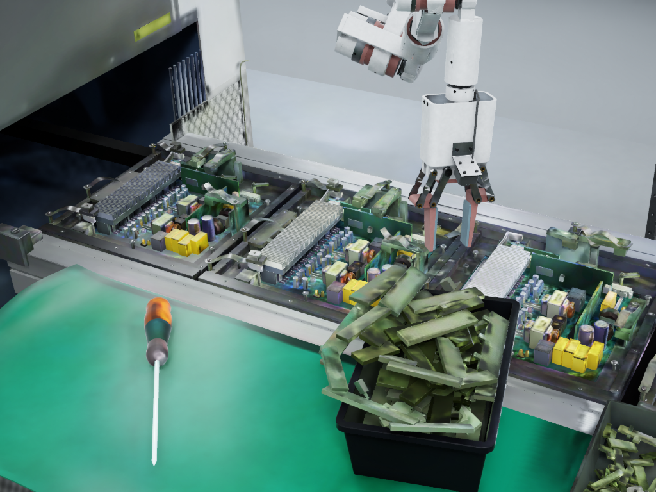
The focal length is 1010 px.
Estimate the camera's range to the orange handled screwdriver @ x=163, y=321.
A. 0.86 m B. 1.29 m
Answer: B
Estimate the camera's range to the point at x=62, y=18.
A. 1.47 m B. 3.15 m
Answer: A
Estimate the camera's range to the point at x=384, y=456.
A. 0.40 m B. 0.25 m C. 0.65 m D. 1.06 m
Answer: D
Estimate the camera's range to the point at x=362, y=305.
A. 1.18 m B. 2.13 m
Answer: A
Estimate the camera's range to the point at x=490, y=473.
A. 0.44 m B. 1.09 m C. 0.69 m
Answer: B
Estimate the camera's range to the point at x=349, y=48.
A. 1.50 m B. 2.72 m
Answer: A
Can you see whether the point at x=50, y=415 or the point at x=69, y=6 is farther from the camera?
A. the point at x=50, y=415 B. the point at x=69, y=6
Answer: B
